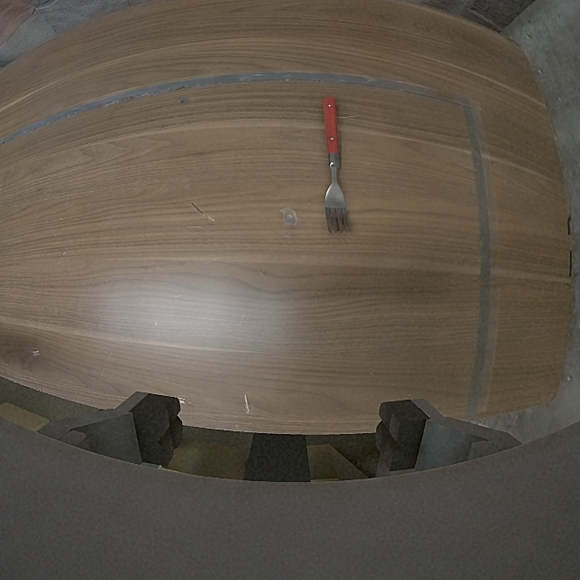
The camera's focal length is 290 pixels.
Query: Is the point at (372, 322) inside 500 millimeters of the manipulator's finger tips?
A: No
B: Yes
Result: B: Yes
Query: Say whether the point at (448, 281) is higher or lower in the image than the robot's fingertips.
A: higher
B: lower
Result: A: higher
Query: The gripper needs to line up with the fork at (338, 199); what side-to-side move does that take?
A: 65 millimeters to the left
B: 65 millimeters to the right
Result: B: 65 millimeters to the right
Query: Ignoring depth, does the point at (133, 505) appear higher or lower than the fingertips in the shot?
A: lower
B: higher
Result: A: lower
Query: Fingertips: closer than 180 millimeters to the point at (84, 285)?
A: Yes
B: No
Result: B: No
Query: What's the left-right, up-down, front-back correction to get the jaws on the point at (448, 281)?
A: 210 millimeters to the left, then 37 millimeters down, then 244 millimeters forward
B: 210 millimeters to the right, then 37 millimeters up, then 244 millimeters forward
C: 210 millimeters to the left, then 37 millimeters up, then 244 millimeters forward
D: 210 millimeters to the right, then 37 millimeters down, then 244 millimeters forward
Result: B: 210 millimeters to the right, then 37 millimeters up, then 244 millimeters forward
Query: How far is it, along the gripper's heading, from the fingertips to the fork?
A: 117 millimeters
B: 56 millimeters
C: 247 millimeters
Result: C: 247 millimeters
